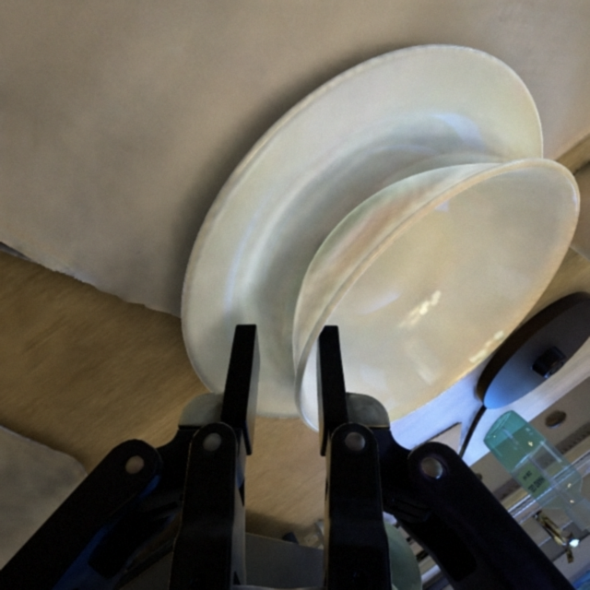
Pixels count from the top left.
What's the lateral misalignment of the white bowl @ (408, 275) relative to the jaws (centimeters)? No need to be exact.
6 cm to the right
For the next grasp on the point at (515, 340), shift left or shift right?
right
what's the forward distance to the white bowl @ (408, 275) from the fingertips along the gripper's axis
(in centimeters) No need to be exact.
6 cm
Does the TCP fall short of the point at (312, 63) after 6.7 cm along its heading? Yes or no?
no
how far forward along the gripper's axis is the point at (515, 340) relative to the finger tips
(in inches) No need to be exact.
5 in
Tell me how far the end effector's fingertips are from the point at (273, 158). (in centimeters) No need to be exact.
6 cm
